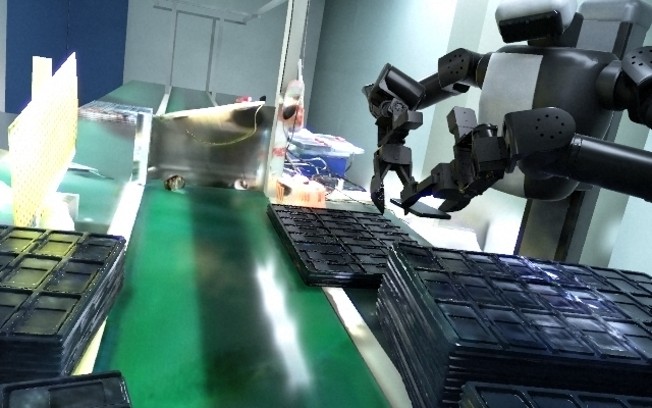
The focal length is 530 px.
proximity winner the point at [401, 152] vs the point at [6, 340]: point at [6, 340]
camera range to the point at [290, 401] (inches): 29.1
measured depth of the black tray grid at [318, 277] (inches): 44.7
the point at [295, 183] z distance from camera (inches): 69.6
depth of the point at [503, 188] (inches): 49.4
the point at [627, 99] compared to the point at [439, 89], nearer: point at [627, 99]
